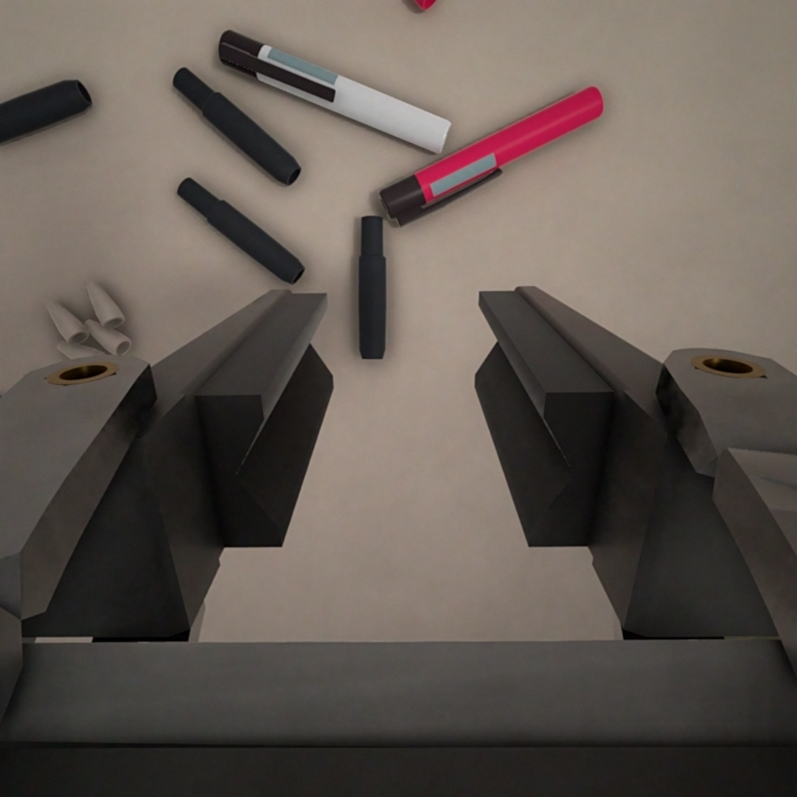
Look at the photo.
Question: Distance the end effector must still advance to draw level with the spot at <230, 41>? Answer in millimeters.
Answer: 97

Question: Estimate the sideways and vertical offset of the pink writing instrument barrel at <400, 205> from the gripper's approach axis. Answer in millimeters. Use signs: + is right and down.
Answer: [-1, -24]

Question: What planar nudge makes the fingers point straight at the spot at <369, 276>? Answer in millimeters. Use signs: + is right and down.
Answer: [-12, 0]

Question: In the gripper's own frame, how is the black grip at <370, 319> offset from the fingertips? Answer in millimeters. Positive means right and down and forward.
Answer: [-12, 14, 71]

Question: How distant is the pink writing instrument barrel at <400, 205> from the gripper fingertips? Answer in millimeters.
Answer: 86

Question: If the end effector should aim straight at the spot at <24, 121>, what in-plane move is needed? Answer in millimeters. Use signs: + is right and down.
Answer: [-131, -50]

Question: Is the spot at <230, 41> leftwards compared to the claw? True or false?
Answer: True.

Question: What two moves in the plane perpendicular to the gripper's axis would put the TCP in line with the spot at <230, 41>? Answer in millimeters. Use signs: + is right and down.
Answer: [-58, -74]

